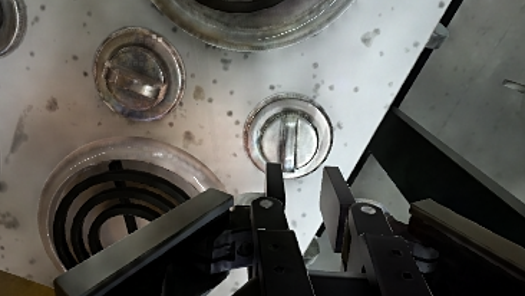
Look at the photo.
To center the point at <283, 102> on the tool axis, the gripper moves 0.6 centimeters to the left and 2.4 centimeters up.
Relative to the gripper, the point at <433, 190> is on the right.
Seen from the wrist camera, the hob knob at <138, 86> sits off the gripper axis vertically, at 3.6 centimeters up.
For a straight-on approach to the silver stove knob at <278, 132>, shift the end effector 0.8 centimeters to the left and 0.7 centimeters up.
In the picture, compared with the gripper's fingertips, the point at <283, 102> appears higher.
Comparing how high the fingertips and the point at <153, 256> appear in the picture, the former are higher.
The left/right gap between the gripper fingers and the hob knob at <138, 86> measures 8.5 centimeters to the left.
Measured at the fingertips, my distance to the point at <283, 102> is 5.8 centimeters.
